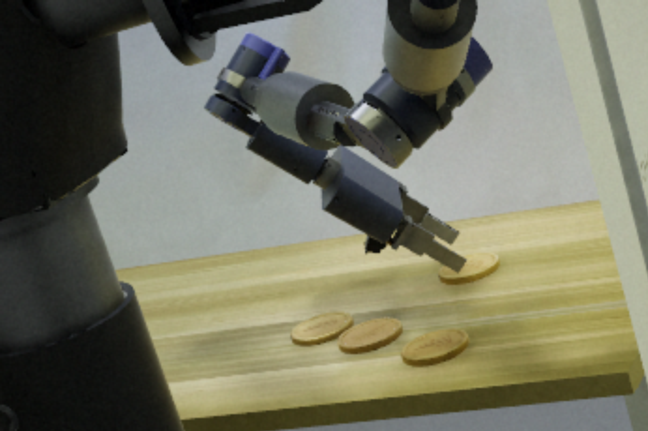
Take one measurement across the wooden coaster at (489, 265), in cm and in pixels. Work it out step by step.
True size ≈ 7.7 cm
Edge pixels: (438, 278), (498, 258)
Size in the image = √((498 − 438)² + (278 − 258)²) = 63 px
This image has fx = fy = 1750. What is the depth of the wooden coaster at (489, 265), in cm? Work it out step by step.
Distance = focal length × true size / size in the image = 1750 × 7.7 / 63 = 213.9 cm
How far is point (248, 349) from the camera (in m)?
2.07
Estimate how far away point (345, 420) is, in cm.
185.5
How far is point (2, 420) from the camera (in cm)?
153.8
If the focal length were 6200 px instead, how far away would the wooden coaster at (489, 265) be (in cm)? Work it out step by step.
Distance = focal length × true size / size in the image = 6200 × 7.7 / 63 = 757.8 cm
